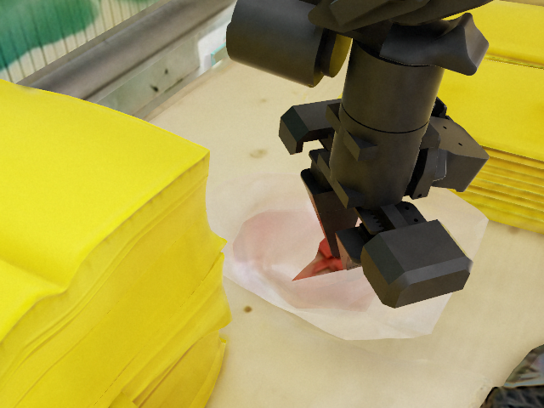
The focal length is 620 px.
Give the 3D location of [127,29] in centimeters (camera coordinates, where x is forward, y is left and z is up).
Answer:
(78.0, 18.1, 21.9)

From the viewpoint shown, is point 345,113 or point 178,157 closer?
point 178,157

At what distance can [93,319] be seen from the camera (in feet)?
0.971

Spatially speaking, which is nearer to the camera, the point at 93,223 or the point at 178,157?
the point at 93,223

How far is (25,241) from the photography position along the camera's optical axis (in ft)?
0.883

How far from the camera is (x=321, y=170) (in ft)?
1.437

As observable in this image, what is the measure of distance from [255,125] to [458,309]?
0.331 meters

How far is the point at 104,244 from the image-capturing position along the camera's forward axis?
271mm

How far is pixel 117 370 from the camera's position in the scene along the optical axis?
326mm

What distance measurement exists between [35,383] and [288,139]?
0.270 m

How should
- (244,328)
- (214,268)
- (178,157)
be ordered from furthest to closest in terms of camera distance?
(244,328)
(214,268)
(178,157)

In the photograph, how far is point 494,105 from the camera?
55.7cm

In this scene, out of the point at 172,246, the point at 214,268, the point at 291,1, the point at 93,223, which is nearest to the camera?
the point at 93,223

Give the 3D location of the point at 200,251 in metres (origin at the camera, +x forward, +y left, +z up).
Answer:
(0.378, 0.044, -0.029)

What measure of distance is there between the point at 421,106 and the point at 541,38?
13.99 inches

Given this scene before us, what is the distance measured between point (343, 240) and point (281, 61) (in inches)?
5.09

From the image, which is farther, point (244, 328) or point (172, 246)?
point (244, 328)

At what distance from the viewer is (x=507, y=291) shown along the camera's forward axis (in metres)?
0.505

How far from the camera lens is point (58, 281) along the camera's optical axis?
0.258 metres

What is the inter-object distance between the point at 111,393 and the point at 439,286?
0.202 m

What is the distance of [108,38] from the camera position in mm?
761

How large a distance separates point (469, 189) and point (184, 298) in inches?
12.37

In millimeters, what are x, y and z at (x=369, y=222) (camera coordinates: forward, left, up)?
(416, -65, -12)
